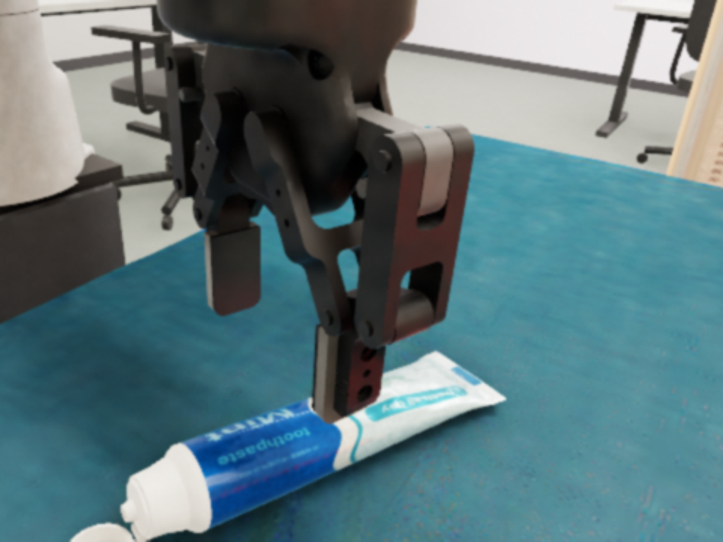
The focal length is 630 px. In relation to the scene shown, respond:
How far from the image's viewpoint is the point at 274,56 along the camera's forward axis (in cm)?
17.5

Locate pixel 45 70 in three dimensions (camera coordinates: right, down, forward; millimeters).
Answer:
(-259, -165, 505)

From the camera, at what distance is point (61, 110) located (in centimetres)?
53.1

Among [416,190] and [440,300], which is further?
[440,300]

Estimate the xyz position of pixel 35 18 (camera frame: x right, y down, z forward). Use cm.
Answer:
(-25.7, -19.9, 48.5)

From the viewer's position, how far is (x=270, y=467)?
249 mm

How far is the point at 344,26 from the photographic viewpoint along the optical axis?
0.16 meters

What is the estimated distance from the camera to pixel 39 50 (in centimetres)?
49.4

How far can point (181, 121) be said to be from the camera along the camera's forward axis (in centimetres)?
23.7

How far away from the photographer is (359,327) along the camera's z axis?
0.17 metres

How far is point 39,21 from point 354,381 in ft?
1.50

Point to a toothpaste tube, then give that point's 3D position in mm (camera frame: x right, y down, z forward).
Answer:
[277, 464], at (-34, 78, 251)

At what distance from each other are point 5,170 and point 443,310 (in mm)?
443

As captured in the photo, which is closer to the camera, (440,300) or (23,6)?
(440,300)

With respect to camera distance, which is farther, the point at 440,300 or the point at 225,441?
the point at 225,441

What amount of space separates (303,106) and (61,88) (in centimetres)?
45.4

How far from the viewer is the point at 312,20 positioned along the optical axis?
152mm

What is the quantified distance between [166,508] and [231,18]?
6.74 inches
